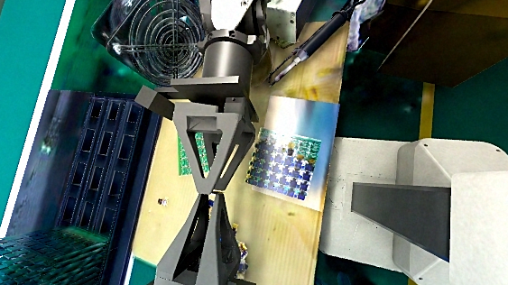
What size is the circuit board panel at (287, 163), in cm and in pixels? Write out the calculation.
Real span ~ 11.5 cm
Edge pixels: (251, 154), (313, 170)
Span in pixels = sqrt((313 - 251)**2 + (170 - 154)**2) = 64 px
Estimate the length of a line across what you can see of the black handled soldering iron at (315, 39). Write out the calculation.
Real span ~ 18.4 cm
Edge pixels: (274, 78), (350, 7)
Span in pixels = sqrt((350 - 274)**2 + (78 - 7)**2) = 104 px
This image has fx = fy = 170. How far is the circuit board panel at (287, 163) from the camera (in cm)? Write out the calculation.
Distance from the camera = focal length * real span / span in pixels = 170 * 11.5 / 64 = 30.5 cm
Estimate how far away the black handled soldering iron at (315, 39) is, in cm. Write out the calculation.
Distance from the camera = focal length * real span / span in pixels = 170 * 18.4 / 104 = 30.1 cm
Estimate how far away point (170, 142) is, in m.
0.393
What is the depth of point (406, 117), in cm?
92.1
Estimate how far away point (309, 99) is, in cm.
32.8
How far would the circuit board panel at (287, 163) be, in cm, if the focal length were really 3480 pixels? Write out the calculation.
Distance from the camera = focal length * real span / span in pixels = 3480 * 11.5 / 64 = 625.3 cm
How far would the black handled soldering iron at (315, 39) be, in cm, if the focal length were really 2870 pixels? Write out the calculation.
Distance from the camera = focal length * real span / span in pixels = 2870 * 18.4 / 104 = 507.8 cm
